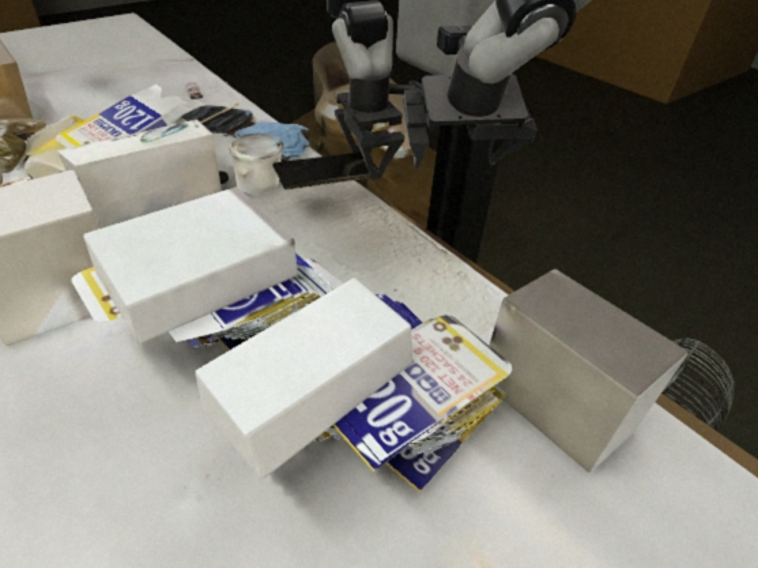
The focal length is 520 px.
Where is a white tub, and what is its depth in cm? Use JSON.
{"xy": [263, 172], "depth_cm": 87.3}
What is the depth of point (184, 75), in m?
1.314
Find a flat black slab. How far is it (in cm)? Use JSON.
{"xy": [330, 172], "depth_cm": 79.3}
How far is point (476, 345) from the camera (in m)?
0.514
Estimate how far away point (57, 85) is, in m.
1.259
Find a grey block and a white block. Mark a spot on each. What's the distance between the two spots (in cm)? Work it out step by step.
Grey block: at (598, 346), depth ≈ 48.0 cm
White block: at (351, 324), depth ≈ 46.8 cm
Gap in the image plane ≈ 22.8 cm
Depth gap = 48.0 - 46.8 = 1.2 cm
Total distance = √(gap in the image plane² + depth gap²) = √(22.8² + 1.2²) = 22.8 cm
